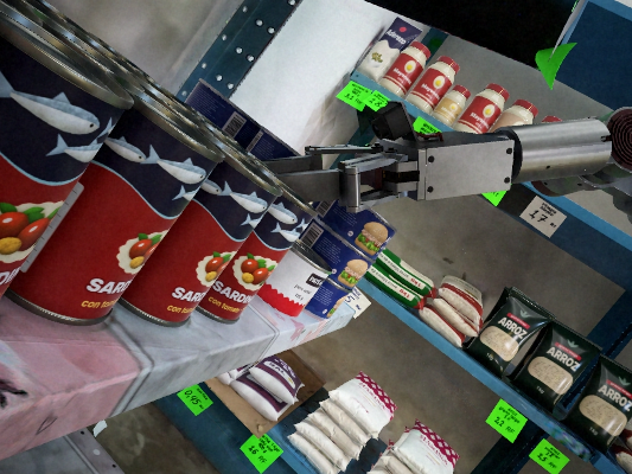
**Question:** What's the as-the-crow-flies distance from the sauce jar at (417,97) to the flour bag at (363,389)?
[A] 1356 mm [B] 732 mm
**Answer:** B

**Question:** Can you measure the dark green rice bag at (614,408) to the surface at (404,84)?
[A] 1466 mm [B] 2456 mm [C] 875 mm [D] 4115 mm
**Answer:** C

**Question:** Let me know the depth of the sauce jar at (417,97).
[A] 1162 mm [B] 2121 mm [C] 637 mm [D] 3869 mm
**Answer:** A

**Question:** So how far away from us is the flour bag at (363,389) in this picture?
[A] 785 mm [B] 1148 mm
**Answer:** B

**Question:** camera to the surface at (463,143) distance pls
[A] 255 mm [B] 358 mm
**Answer:** B

**Question:** depth from camera for the dark green rice bag at (614,408)
[A] 2130 mm [B] 1015 mm
**Answer:** B

**Question:** how far away is the surface at (427,442) from the camera in this shot
[A] 1100 mm [B] 1976 mm
**Answer:** A

